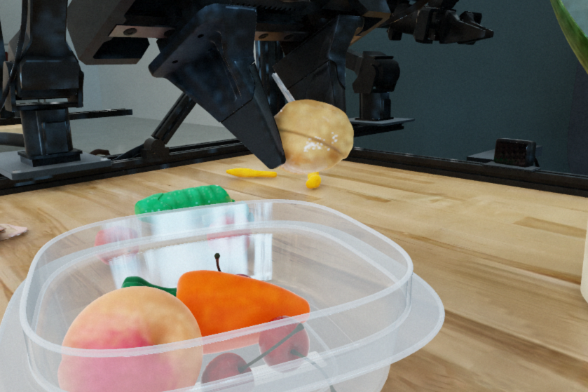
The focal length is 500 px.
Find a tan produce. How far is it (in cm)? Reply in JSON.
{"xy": [305, 132], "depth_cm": 23.7}
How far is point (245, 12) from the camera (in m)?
0.223
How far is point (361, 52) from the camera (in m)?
2.079
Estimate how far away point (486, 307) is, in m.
0.292
